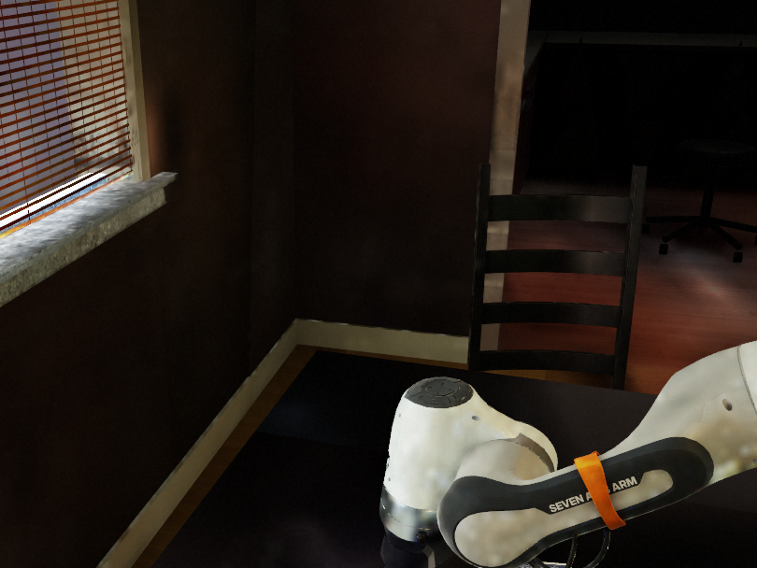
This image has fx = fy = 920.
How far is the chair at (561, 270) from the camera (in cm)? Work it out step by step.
Actual size ≈ 39.0 cm
Endpoints: (473, 262), (636, 278)
Size in the image = √((636 - 473)² + (278 - 262)²) = 164 px
Distance from the camera = focal length · actual size / size in the image = 920 · 39.0 / 164 = 218.8 cm
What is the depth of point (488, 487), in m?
0.875
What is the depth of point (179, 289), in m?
2.618
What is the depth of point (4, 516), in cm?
188.7
